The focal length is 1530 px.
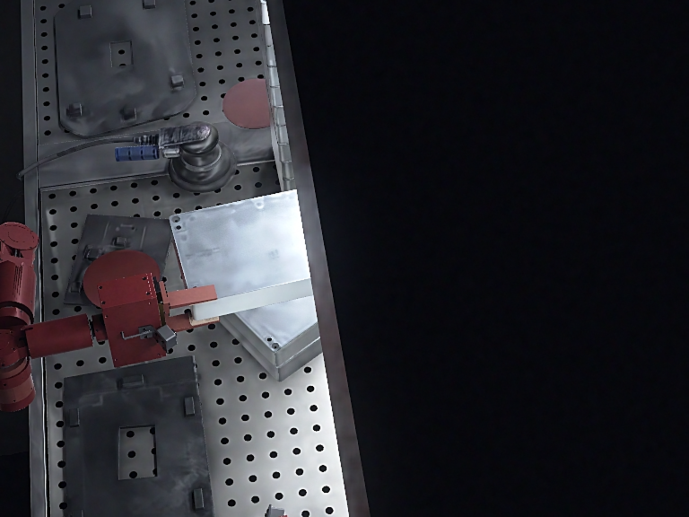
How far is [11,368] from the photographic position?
2039 millimetres

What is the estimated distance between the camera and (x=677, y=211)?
124.6cm

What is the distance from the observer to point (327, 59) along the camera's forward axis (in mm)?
1359

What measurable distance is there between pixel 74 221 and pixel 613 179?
1.465 metres

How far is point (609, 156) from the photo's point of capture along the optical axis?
1283 millimetres

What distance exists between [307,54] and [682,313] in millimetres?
412

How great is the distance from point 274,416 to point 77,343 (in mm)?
398

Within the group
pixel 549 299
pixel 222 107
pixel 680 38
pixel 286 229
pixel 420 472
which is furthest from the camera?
pixel 222 107

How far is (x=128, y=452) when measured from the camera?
7.544 feet

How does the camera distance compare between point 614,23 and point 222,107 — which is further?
point 222,107

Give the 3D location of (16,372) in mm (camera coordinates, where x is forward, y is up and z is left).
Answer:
(2043, -153, 438)

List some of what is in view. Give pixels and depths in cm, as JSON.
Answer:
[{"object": "dark grey fixture plate", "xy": [91, 464], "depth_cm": 227.7}]

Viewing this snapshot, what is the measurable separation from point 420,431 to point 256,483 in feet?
3.818

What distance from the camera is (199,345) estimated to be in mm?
2406

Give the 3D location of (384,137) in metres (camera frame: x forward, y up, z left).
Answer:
(1.302, 0.103, -0.034)

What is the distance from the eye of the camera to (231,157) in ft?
8.615

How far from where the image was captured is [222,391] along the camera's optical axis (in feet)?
7.723

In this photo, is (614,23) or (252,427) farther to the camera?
(252,427)
